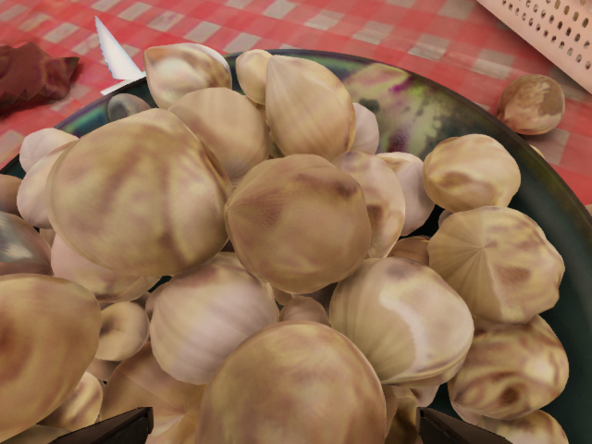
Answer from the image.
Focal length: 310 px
further back: the garlic bulb at [310, 104] or the point at [4, 351]	The garlic bulb at [310, 104].
further back: the point at [13, 320] or the point at [128, 69]	The point at [128, 69].
further back: the point at [399, 167] or the point at [141, 216]	The point at [399, 167].
camera-to-point at [319, 255] distance	0.08 meters.
true distance the point at [319, 255] to the point at [13, 320]	0.08 meters.
distance camera to the point at [282, 242]	0.08 meters.
the garlic bulb at [310, 104] to the point at [282, 242] straight line	0.06 meters.
